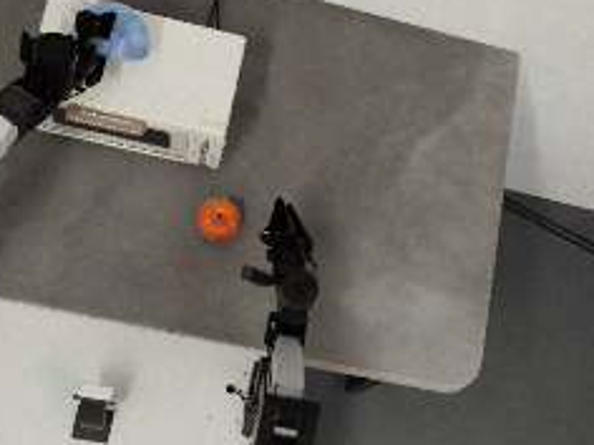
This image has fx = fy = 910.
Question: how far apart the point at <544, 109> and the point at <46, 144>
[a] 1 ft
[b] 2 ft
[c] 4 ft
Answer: [c]

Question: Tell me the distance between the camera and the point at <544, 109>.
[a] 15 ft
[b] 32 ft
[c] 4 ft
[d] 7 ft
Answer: [d]

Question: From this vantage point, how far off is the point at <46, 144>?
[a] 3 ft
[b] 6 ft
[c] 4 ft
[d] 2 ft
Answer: [b]

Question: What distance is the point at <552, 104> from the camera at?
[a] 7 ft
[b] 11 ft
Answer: [a]

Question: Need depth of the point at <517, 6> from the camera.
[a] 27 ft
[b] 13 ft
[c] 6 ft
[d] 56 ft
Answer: [c]

